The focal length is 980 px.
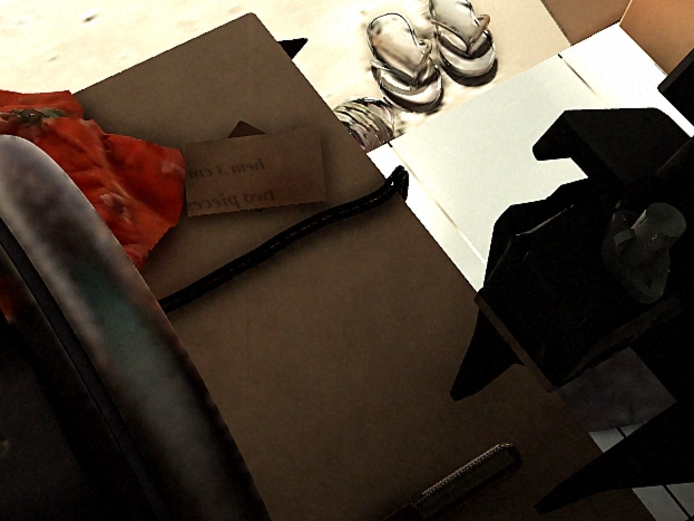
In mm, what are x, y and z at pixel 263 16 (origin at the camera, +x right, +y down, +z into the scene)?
(-134, -393, 1567)

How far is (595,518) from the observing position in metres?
0.370

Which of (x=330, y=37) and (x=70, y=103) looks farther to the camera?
(x=330, y=37)

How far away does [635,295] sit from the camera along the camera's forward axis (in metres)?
0.187

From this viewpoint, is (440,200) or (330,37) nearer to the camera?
(440,200)

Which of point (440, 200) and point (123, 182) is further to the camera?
point (440, 200)

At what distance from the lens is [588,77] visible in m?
1.431

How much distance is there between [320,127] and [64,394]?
0.896ft

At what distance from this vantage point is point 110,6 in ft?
5.082

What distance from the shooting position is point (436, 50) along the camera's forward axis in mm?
1565

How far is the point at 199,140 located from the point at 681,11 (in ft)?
3.627

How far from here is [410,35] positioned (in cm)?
155.5

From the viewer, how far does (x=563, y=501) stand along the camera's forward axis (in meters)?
0.298

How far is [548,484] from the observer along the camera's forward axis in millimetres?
374

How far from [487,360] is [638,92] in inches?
47.60

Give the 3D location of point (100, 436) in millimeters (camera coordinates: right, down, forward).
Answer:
(-44, 31, 171)

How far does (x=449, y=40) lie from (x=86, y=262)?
1451 mm

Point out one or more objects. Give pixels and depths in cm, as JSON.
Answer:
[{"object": "brown cardboard card", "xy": [240, 163], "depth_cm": 42.3}, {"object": "flip flop", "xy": [401, 89], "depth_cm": 151.4}]
